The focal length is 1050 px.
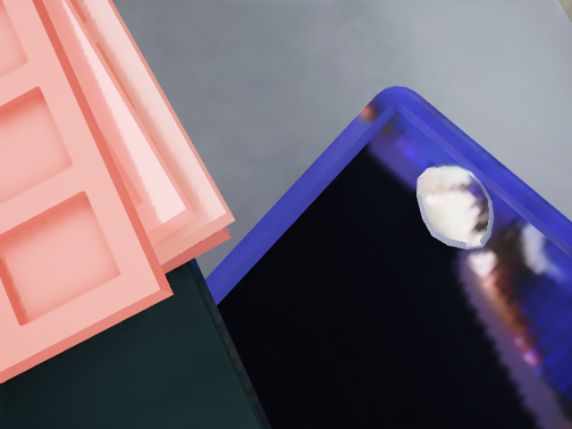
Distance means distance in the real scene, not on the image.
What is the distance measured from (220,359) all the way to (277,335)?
0.336 meters

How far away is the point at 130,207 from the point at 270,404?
1.421 ft

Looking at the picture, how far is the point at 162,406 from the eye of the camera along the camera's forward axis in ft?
2.119

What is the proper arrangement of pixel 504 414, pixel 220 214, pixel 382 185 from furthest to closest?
1. pixel 382 185
2. pixel 504 414
3. pixel 220 214

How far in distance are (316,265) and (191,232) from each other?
0.383 metres

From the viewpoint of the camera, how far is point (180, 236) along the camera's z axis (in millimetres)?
613

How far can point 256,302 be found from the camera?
3.243 feet

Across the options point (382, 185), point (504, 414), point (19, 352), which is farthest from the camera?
point (382, 185)

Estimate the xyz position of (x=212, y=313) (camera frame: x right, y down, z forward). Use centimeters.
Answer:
(-4.6, 6.2, 65.3)

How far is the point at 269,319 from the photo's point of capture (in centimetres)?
98.3

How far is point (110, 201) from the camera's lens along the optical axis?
0.567m

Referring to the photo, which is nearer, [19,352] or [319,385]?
[19,352]

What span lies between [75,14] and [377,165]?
42.0cm

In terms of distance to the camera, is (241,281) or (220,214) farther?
(241,281)

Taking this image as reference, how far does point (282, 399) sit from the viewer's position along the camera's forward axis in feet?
3.169

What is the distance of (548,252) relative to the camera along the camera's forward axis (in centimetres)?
94.7

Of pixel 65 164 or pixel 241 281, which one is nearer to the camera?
pixel 65 164

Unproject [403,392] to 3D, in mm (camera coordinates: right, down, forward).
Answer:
(106, 161, 947)

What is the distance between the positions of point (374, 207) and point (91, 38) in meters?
0.410

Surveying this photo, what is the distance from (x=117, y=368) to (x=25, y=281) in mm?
104

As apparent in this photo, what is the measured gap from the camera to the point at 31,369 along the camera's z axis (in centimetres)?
66.6

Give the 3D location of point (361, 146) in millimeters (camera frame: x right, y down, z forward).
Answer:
(73, -66, 1012)

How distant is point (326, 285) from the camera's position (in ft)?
3.212
